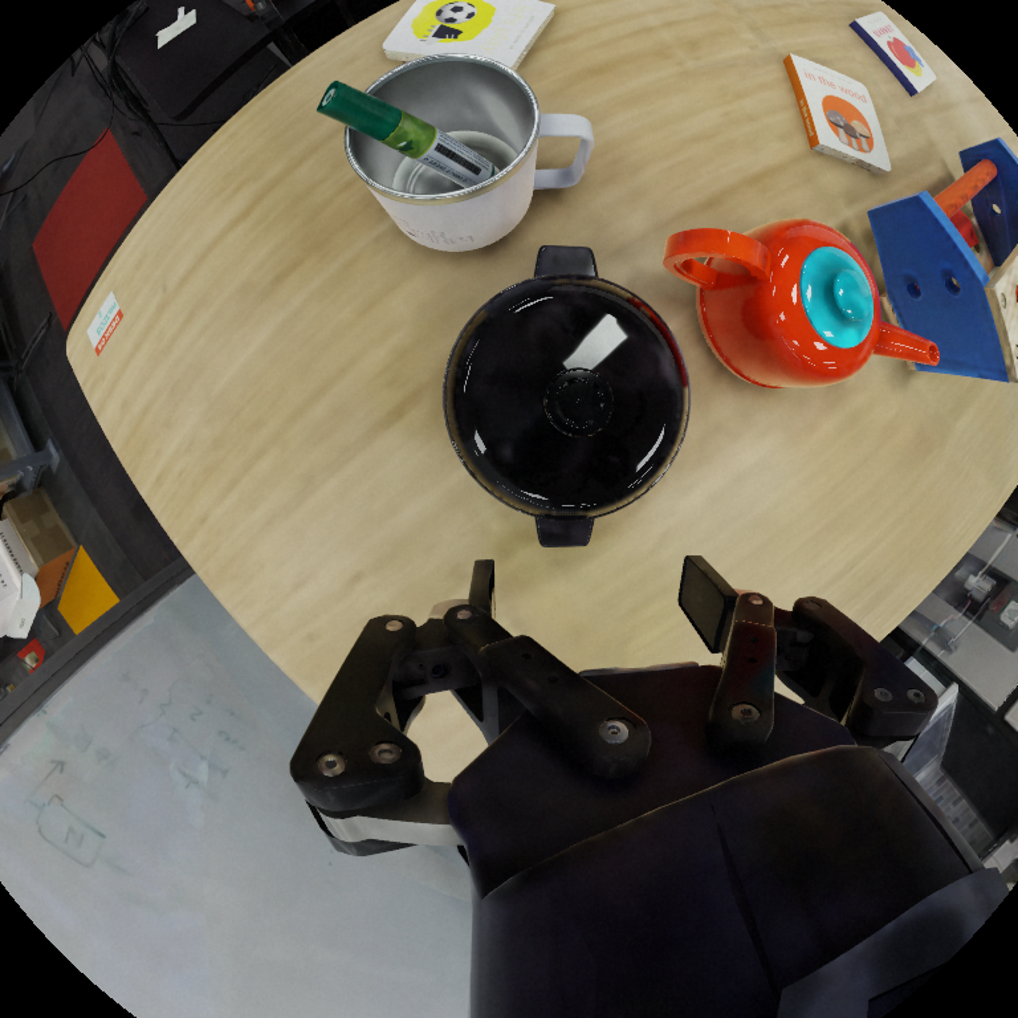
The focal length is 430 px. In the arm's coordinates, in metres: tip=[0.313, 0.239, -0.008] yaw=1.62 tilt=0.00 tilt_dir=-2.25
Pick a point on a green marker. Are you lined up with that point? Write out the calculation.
Green marker: pixel (464, 166)
Spot straight below the gripper: (568, 519)
Gap right in the picture ≈ -0.054 m
Gap up in the picture ≈ 0.188 m
Picture right, in the arm's axes = (cos(yaw), sin(yaw)) = (cos(1.62), sin(1.62)) = (-0.049, 0.999)
Picture up, in the arm's axes = (-sin(yaw), cos(yaw)) = (-0.999, -0.049)
Move = gap right × picture right + gap up × picture up = -0.054 × (-0.049, 0.999) + 0.188 × (-0.999, -0.049) = (-0.185, -0.063) m
Goal = tip + move = (0.313, 0.239) + (-0.185, -0.063) = (0.128, 0.176) m
Length of the move = √((-0.185)² + (-0.063)²) = 0.195 m
Lined up (within 0.02 m)? 0.195 ≥ 0.02, so no
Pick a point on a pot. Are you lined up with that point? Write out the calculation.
Pot: pixel (578, 255)
Spot straight below the gripper: (568, 519)
Gap right in the picture ≈ 0.004 m
Gap up in the picture ≈ 0.137 m
Picture right, in the arm's axes = (cos(yaw), sin(yaw)) = (cos(1.62), sin(1.62)) = (-0.049, 0.999)
Picture up, in the arm's axes = (-sin(yaw), cos(yaw)) = (-0.999, -0.049)
Move = gap right × picture right + gap up × picture up = 0.004 × (-0.049, 0.999) + 0.137 × (-0.999, -0.049) = (-0.137, -0.003) m
Goal = tip + move = (0.313, 0.239) + (-0.137, -0.003) = (0.176, 0.236) m
Length of the move = √((-0.137)² + (-0.003)²) = 0.137 m
Lined up (within 0.02 m)? 0.137 ≥ 0.02, so no
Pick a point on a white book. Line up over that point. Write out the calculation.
White book: pixel (818, 130)
Spot straight below the gripper: (568, 519)
Gap right in the picture ≈ 0.210 m
Gap up in the picture ≈ 0.298 m
Picture right, in the arm's axes = (cos(yaw), sin(yaw)) = (cos(1.62), sin(1.62)) = (-0.049, 0.999)
Picture up, in the arm's axes = (-sin(yaw), cos(yaw)) = (-0.999, -0.049)
Move = gap right × picture right + gap up × picture up = 0.210 × (-0.049, 0.999) + 0.298 × (-0.999, -0.049) = (-0.308, 0.195) m
Goal = tip + move = (0.313, 0.239) + (-0.308, 0.195) = (0.005, 0.434) m
Length of the move = √((-0.308)² + 0.195²) = 0.365 m
Lined up to begin with (within 0.02 m)? 0.365 ≥ 0.02, so no
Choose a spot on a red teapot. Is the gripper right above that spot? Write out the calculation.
Red teapot: pixel (752, 279)
Spot straight below the gripper: (568, 519)
Gap right in the picture ≈ 0.095 m
Gap up in the picture ≈ 0.133 m
Picture right, in the arm's axes = (cos(yaw), sin(yaw)) = (cos(1.62), sin(1.62)) = (-0.049, 0.999)
Picture up, in the arm's axes = (-sin(yaw), cos(yaw)) = (-0.999, -0.049)
Move = gap right × picture right + gap up × picture up = 0.095 × (-0.049, 0.999) + 0.133 × (-0.999, -0.049) = (-0.138, 0.088) m
Goal = tip + move = (0.313, 0.239) + (-0.138, 0.088) = (0.175, 0.327) m
Length of the move = √((-0.138)² + 0.088²) = 0.164 m
Lined up (within 0.02 m)? 0.164 ≥ 0.02, so no
